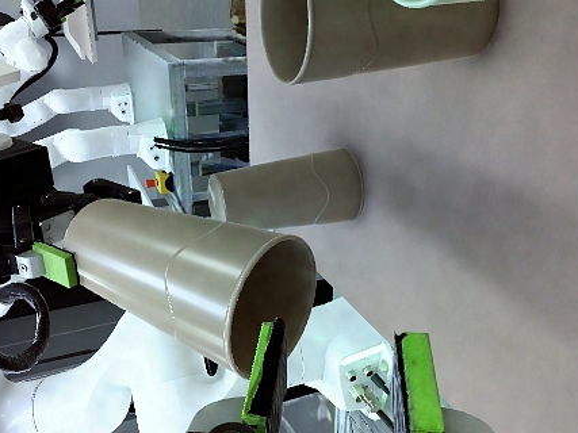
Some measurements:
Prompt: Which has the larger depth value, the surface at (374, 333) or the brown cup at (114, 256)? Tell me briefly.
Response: It would be the surface at (374, 333).

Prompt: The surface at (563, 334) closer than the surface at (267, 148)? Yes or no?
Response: Yes

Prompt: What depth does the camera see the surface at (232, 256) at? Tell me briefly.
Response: 12.7 inches from the camera.

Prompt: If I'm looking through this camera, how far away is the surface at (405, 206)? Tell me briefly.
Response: Its depth is about 22.9 inches.

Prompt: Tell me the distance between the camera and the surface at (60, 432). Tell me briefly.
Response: That's 33.1 inches.

